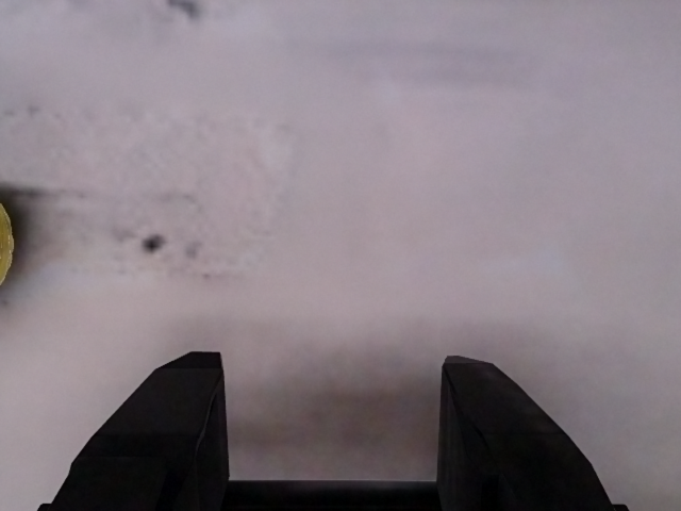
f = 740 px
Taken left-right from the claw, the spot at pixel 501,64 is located 3.5 cm to the right.
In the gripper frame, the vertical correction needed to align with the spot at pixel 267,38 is 6.6 cm up.
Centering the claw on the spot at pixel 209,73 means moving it 2.7 cm to the left and 5.9 cm up.
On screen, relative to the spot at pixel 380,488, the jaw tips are higher.
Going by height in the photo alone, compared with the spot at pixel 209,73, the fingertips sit lower.
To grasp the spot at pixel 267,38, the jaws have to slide left.
